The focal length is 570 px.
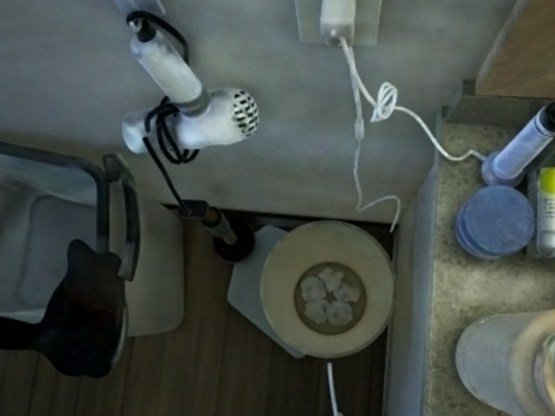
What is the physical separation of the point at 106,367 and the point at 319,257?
0.641m

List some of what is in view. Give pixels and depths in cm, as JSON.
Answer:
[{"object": "waste bin", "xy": [352, 289], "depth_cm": 140.0}, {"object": "hair dryer", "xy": [183, 104], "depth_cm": 61.2}, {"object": "tall bin", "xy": [80, 269], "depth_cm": 88.8}, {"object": "blue jar", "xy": [496, 221], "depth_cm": 56.7}]

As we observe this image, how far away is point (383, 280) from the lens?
1187 mm

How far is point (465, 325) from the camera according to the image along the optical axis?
60.2 cm

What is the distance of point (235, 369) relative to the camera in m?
1.445

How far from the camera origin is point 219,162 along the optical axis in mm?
1000

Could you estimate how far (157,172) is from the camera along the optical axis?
1.119 meters

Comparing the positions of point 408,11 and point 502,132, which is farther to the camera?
point 502,132

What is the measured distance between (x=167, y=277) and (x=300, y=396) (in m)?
0.450

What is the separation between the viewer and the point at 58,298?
86.8 cm

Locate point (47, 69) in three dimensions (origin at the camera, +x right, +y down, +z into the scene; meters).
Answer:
(-0.276, -0.167, 0.671)

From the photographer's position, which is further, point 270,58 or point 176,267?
point 176,267

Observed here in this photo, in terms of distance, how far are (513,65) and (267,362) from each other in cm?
109.6

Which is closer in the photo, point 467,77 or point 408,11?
point 408,11

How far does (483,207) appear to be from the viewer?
571 mm

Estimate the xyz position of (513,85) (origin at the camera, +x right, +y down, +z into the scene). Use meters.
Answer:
(0.224, -0.116, 0.544)

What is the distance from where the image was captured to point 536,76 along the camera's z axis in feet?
1.705

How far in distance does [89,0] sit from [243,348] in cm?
109.7
